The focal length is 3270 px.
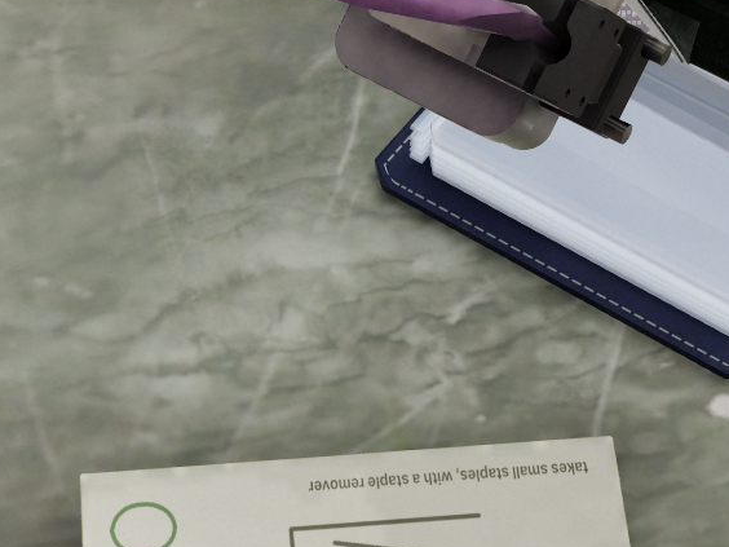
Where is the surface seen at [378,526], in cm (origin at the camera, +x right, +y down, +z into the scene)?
(0.3, 5.3, 68.0)

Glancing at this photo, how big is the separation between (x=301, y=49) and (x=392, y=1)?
0.765 ft

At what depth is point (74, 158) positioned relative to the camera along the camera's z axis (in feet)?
2.571

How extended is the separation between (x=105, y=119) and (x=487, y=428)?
0.128 metres

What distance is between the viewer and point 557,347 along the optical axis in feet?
2.462

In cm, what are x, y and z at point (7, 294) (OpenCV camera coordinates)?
(-8.3, 0.5, 75.9)

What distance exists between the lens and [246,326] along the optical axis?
754 millimetres

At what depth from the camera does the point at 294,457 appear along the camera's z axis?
73.2 centimetres

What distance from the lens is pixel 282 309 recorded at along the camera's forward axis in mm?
757

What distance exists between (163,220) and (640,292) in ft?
0.373

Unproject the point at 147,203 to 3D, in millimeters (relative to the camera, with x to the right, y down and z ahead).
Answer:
(-51, -17, 775)

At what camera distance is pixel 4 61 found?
2.631 feet

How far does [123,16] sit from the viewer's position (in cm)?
81.1

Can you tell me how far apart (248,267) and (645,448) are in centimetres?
10.3

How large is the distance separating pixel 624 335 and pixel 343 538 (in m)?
0.106

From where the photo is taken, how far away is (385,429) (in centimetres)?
73.7

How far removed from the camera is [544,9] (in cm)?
58.9
